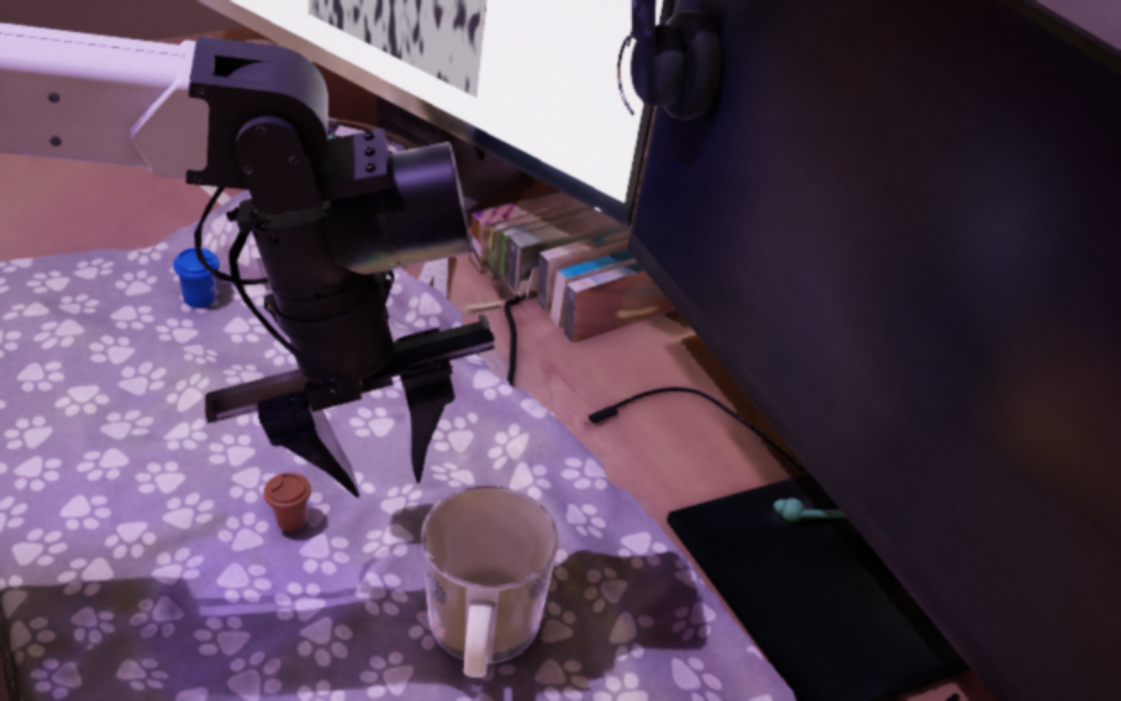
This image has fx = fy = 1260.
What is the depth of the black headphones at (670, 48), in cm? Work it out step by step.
True size ≈ 6.6 cm
Edge pixels: (665, 109), (673, 14)
Size in the image = √((673 − 665)² + (109 − 14)²) = 95 px
Depth = focal length × true size ÷ size in the image = 1260 × 6.6 ÷ 95 = 87.5 cm
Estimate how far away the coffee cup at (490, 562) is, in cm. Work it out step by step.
True size ≈ 11.6 cm
Edge pixels: (490, 486), (490, 662)
Size in the image = 662 − 486 = 176 px
Depth = focal length × true size ÷ size in the image = 1260 × 11.6 ÷ 176 = 83.0 cm
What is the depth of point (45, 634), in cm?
83.4
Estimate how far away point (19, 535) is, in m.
0.895
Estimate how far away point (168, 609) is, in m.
0.854
